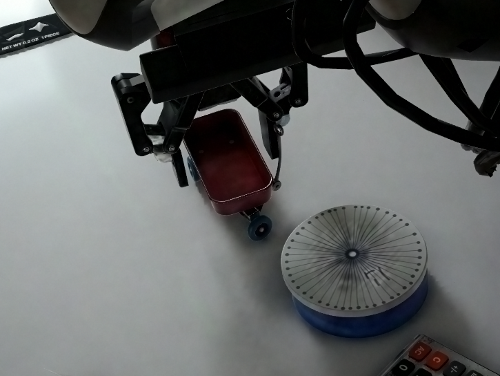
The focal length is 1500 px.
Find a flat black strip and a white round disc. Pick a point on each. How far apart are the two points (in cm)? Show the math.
Flat black strip: at (12, 41), depth ≈ 135.5 cm
White round disc: at (365, 267), depth ≈ 104.1 cm
Difference in the image plane ≈ 32.6 cm
Depth difference = 135.5 - 104.1 = 31.4 cm
Distance = √(difference in the image plane² + depth difference²) = √(32.6² + 31.4²) = 45.3 cm
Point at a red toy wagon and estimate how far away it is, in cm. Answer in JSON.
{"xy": [225, 168], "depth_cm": 115.0}
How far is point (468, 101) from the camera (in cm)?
54.1
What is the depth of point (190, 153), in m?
1.144
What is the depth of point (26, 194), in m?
1.206
